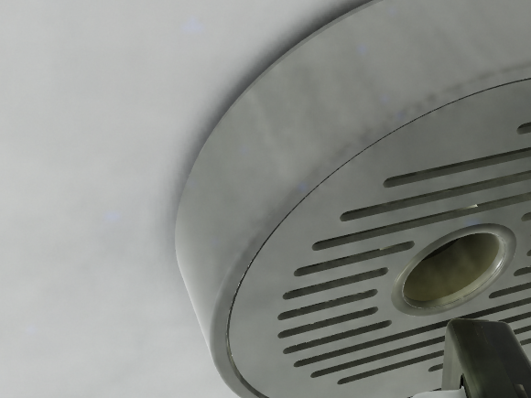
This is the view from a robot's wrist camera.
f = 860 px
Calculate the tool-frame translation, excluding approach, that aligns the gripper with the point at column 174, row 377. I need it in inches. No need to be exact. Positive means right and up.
[-3, -1]
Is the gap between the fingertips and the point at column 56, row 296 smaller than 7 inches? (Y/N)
Y
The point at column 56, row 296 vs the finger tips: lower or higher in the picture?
higher
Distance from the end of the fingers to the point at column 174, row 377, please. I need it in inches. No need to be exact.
3
